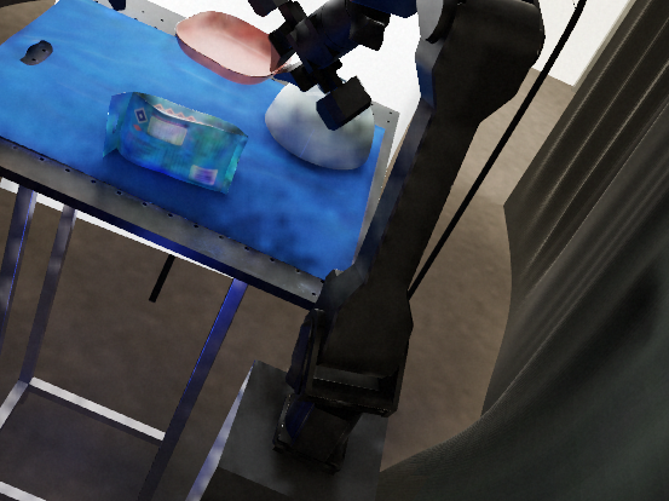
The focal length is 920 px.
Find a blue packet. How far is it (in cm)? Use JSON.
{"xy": [179, 156], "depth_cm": 101.9}
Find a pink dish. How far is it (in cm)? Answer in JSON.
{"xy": [221, 51], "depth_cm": 113.1}
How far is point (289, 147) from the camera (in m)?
1.166
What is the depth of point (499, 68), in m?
0.652
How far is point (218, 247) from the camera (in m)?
0.981
